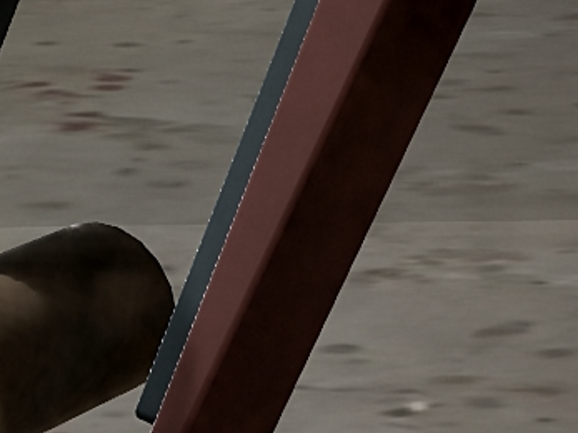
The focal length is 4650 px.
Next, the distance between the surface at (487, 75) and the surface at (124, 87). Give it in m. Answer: 0.17 m.
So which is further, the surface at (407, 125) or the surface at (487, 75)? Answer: The surface at (487, 75).
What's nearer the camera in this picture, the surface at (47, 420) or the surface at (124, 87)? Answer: The surface at (47, 420).
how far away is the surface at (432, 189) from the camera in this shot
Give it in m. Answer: 1.96 m.
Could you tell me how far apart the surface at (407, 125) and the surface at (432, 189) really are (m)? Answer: 1.43 m.
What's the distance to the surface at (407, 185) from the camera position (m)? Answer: 1.96 m.
